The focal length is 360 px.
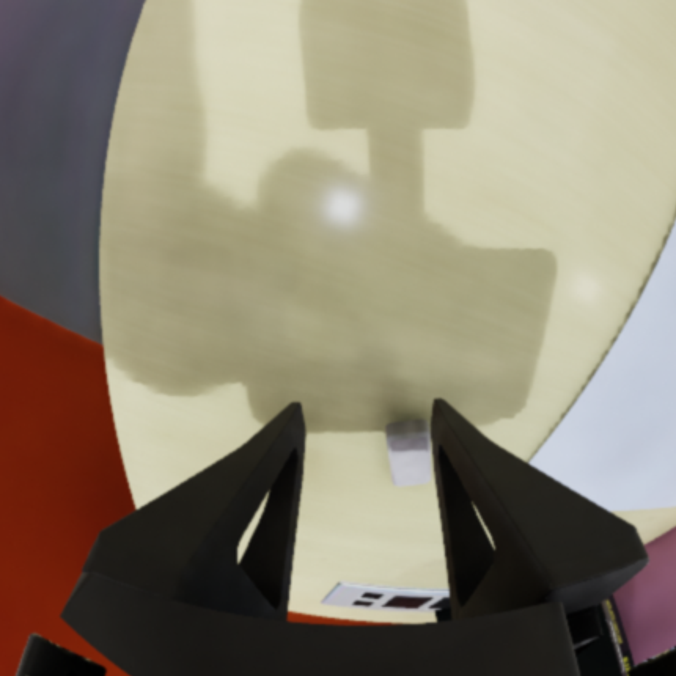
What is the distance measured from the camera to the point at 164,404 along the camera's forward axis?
14.4 cm

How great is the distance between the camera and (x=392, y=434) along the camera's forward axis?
13.0cm

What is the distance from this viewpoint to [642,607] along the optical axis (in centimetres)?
17.5

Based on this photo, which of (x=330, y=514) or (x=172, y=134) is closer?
(x=172, y=134)

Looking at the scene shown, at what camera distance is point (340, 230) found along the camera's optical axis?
0.334 feet

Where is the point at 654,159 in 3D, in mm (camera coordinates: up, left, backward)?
(61, -107, -76)

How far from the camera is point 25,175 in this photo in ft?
1.14

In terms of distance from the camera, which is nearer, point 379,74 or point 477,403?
point 379,74

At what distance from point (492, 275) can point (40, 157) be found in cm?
58.0

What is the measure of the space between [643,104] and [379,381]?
0.14 meters

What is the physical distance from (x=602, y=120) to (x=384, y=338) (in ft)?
0.34

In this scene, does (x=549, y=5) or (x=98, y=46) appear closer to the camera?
(x=549, y=5)

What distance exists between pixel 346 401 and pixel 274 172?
85mm

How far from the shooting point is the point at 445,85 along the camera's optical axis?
77 millimetres

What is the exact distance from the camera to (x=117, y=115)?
0.277 feet

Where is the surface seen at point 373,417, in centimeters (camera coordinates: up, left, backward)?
(-3.1, -1.4, -13.7)

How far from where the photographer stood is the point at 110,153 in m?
0.09
